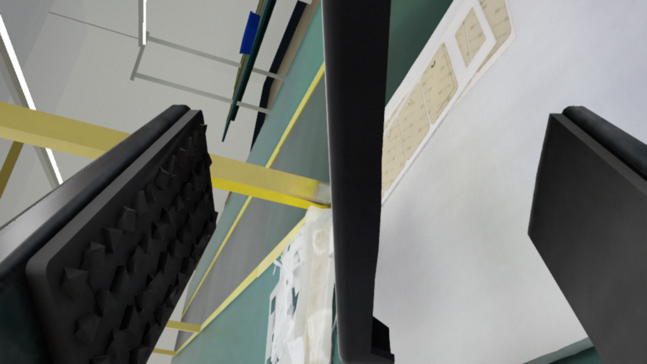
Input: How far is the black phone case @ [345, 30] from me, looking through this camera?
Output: 5.1 centimeters
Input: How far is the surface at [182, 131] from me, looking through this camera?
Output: 7.9 centimeters
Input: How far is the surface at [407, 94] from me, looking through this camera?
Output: 57.5 centimeters
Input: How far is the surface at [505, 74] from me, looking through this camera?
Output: 39.8 centimeters
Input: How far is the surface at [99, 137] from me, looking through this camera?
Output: 76.9 centimeters
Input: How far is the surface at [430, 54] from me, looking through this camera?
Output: 54.7 centimeters
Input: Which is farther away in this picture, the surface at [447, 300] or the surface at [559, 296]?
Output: the surface at [447, 300]
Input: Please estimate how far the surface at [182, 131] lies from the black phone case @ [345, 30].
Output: 3.9 centimeters
